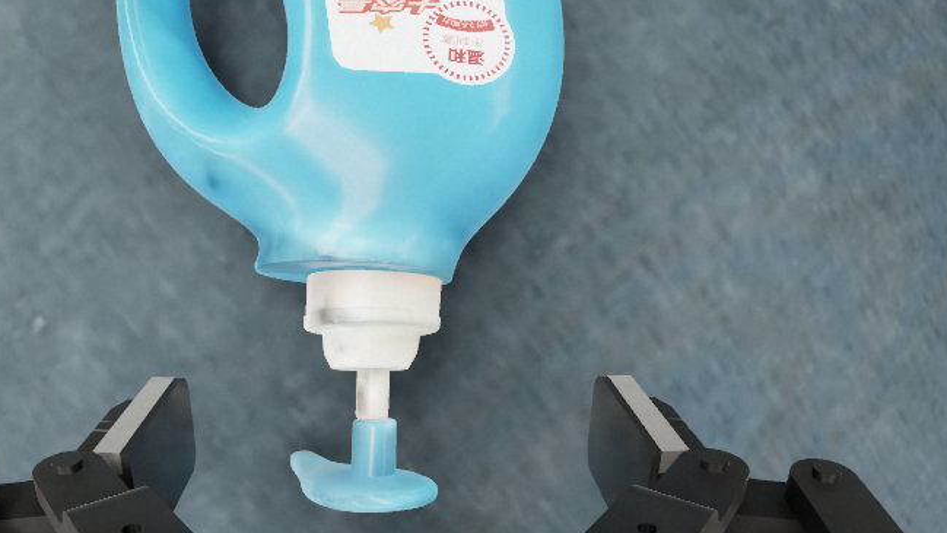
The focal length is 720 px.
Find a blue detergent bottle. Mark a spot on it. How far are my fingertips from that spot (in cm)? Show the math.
Where the fingertips would meet: pixel (391, 408), depth ~ 15.5 cm
Blue detergent bottle: pixel (439, 135), depth ~ 17.2 cm
Ahead = object depth - fingertip depth = 17.2 - 15.5 = 1.7 cm
Right of the fingertips ~ 1.2 cm
Down from the fingertips ~ -6.4 cm
Straight-line distance = sqrt(ahead**2 + right**2 + down**2) = sqrt(1.7**2 + 1.2**2 + (-6.4)**2) = 6.7 cm
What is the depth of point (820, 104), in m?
0.242
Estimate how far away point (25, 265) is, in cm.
24.0
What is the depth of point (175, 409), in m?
0.139
